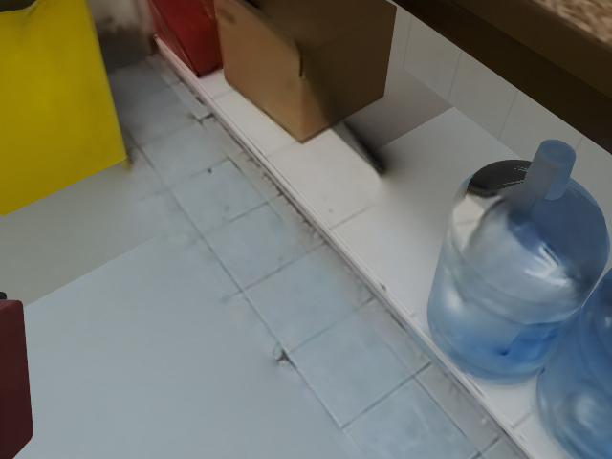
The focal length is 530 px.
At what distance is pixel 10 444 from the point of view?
0.072 metres

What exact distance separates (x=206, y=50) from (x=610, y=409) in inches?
54.20

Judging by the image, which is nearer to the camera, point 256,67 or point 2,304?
point 2,304

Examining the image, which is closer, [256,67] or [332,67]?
[332,67]

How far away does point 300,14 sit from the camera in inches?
53.69

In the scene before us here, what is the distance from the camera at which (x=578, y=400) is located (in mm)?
901

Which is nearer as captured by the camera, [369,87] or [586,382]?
[586,382]

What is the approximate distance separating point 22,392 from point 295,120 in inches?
55.56

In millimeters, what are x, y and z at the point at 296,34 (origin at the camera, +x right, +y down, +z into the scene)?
(-22, -480, 1314)

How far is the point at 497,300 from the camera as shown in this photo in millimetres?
889

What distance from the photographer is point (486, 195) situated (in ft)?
2.912

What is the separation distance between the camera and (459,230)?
903 mm

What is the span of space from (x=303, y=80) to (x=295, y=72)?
1.22 inches

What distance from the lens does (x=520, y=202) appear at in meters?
0.847

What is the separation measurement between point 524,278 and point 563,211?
4.75 inches

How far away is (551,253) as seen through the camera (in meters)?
0.823

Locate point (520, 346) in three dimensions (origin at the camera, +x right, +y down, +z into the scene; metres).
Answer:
(0.383, 0.209, 0.950)
